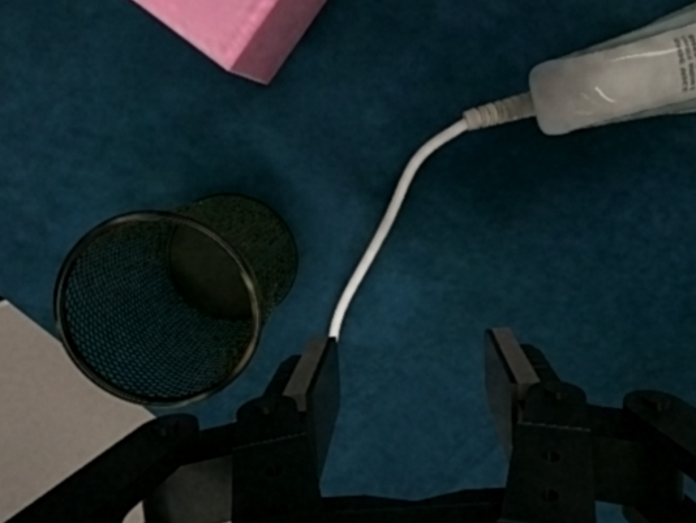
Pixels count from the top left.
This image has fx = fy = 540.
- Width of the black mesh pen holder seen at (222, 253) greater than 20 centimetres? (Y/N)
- N.
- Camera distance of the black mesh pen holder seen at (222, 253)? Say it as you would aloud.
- Thirty-two centimetres.
